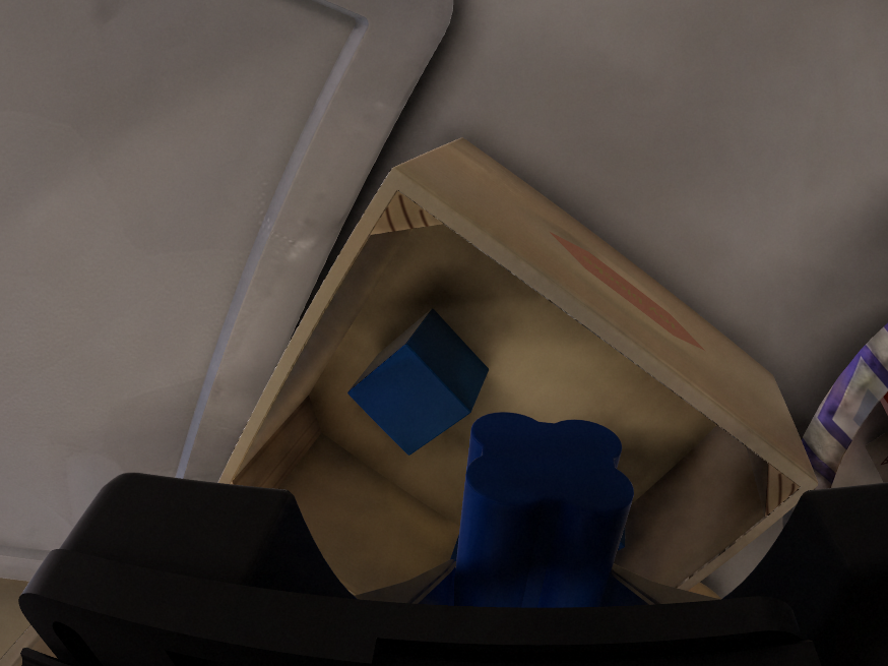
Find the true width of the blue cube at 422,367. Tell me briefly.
About 39 millimeters.

